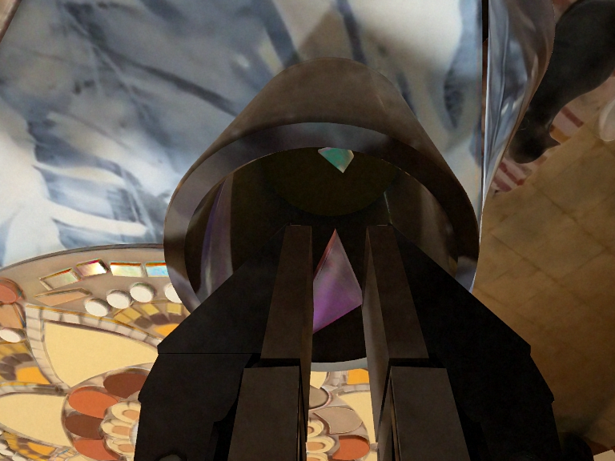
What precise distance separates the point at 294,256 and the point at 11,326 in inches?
10.57

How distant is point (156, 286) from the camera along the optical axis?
21.8cm

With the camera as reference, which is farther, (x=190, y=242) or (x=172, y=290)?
(x=172, y=290)

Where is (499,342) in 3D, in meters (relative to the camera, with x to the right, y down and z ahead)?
(0.031, 0.018, 0.051)

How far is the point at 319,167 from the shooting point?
16.4 cm

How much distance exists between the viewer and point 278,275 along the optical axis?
66mm

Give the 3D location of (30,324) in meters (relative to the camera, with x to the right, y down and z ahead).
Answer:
(-0.185, 0.063, 0.240)

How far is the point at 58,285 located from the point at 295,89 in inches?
8.21

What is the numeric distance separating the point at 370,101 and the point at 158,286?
18.6 cm

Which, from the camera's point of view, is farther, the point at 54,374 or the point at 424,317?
the point at 54,374

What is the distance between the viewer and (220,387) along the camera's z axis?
0.158 feet

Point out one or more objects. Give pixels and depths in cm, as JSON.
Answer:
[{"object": "orange half round tile", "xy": [359, 449], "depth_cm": 32.9}, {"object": "violet shard", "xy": [333, 279], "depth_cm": 8.7}, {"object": "brown rounded tile", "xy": [114, 380], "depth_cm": 27.5}, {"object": "orange rounded tile", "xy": [97, 403], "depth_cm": 29.6}]

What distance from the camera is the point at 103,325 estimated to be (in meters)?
0.237

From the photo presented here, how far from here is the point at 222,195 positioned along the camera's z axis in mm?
109

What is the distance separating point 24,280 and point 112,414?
0.532ft

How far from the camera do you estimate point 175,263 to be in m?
0.089

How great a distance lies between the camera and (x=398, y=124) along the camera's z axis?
0.073 m

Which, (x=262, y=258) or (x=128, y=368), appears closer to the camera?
(x=262, y=258)
